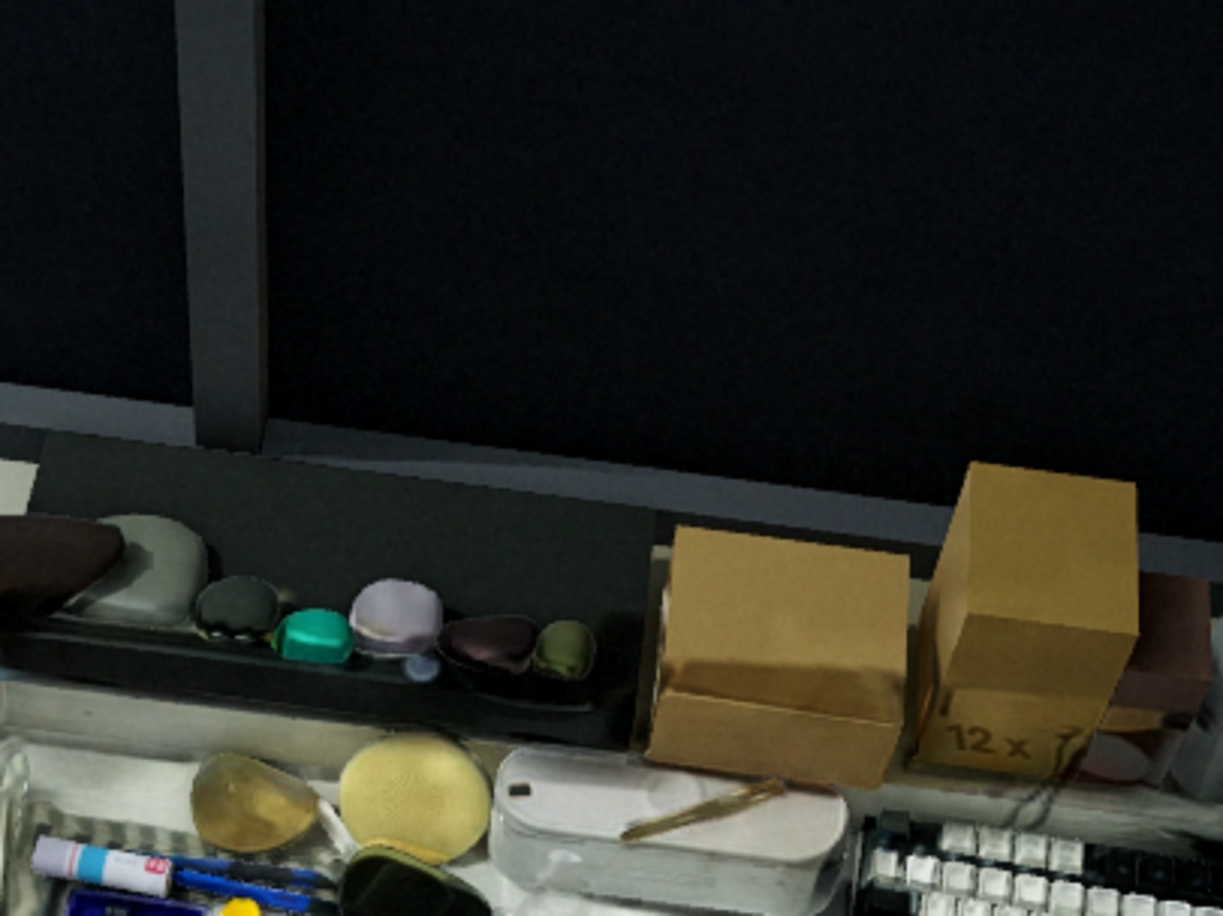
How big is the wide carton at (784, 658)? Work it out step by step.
Real span ≈ 12.6 cm
Endpoints: (660, 642), (906, 674)
Span in the image = √((906 - 660)² + (674 - 642)²) = 248 px
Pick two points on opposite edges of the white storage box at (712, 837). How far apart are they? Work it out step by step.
Real span ≈ 18.1 cm
Endpoints: (494, 810), (846, 854)
Span in the image = √((846 - 494)² + (854 - 810)²) = 355 px
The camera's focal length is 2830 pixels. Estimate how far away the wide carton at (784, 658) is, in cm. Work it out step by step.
Distance = focal length · real span / span in the image = 2830 · 12.6 / 248 = 143.8 cm
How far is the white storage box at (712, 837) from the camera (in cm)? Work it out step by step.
Distance = focal length · real span / span in the image = 2830 · 18.1 / 355 = 144.3 cm
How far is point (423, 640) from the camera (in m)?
1.422
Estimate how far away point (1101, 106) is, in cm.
128.4
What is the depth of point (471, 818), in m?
1.468
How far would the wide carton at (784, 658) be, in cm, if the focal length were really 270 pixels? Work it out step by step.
Distance = focal length · real span / span in the image = 270 · 12.6 / 248 = 13.7 cm
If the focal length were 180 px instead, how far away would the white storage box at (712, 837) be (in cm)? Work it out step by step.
Distance = focal length · real span / span in the image = 180 · 18.1 / 355 = 9.2 cm
